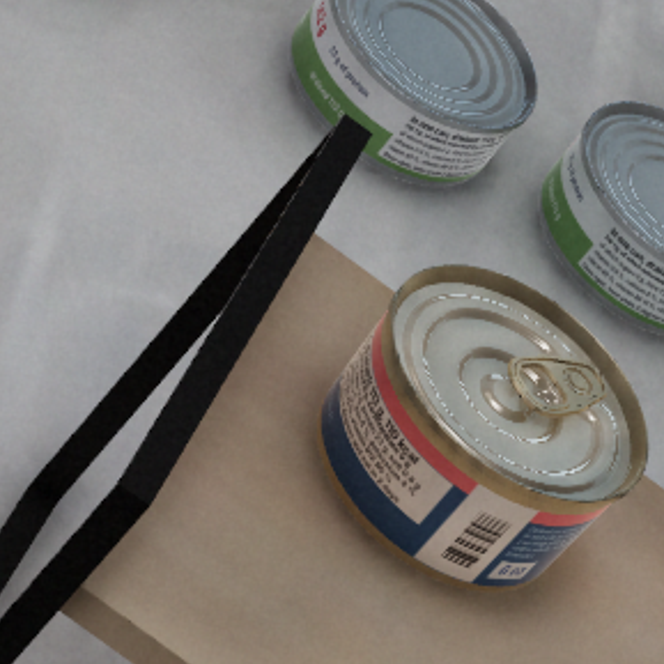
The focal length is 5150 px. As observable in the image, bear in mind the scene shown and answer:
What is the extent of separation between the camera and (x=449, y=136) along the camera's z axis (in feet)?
5.872

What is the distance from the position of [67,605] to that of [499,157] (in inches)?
20.90

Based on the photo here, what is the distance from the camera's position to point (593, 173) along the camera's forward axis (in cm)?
181.6

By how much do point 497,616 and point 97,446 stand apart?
0.186m

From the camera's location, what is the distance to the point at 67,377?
1635 millimetres

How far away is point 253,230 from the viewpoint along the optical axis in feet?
4.967

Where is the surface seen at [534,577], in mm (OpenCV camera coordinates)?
(57, 69, 1446)

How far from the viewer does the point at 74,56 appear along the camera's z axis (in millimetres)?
1751

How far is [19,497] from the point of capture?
1.585 metres

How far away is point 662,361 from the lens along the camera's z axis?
182.1cm

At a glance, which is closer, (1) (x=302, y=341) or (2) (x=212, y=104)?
(1) (x=302, y=341)

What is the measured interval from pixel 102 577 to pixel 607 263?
0.490 meters

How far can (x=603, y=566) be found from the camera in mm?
1476

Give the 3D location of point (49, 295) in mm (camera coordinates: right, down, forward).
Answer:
(-91, -12, 1658)

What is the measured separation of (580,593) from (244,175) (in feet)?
1.110

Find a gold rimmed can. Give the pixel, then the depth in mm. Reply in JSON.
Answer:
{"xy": [504, 435], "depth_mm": 1422}
